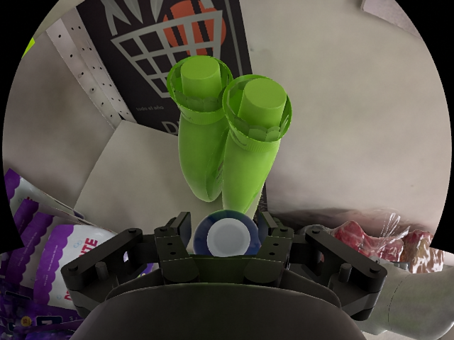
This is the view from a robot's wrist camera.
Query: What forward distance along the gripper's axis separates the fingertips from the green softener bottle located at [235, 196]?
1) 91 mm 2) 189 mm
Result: 1
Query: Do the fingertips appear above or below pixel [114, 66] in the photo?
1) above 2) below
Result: 2
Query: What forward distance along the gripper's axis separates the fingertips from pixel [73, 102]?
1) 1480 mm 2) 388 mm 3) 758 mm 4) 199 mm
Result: 4
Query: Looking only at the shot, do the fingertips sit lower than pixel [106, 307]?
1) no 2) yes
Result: 1
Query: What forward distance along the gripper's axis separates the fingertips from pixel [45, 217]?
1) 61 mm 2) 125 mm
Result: 1
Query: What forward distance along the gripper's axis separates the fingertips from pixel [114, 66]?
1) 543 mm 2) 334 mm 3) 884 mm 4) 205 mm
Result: 4
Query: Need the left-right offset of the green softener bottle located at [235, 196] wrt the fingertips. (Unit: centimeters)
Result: right by 1.3 cm
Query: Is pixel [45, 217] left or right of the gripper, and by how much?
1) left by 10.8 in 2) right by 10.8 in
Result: 1
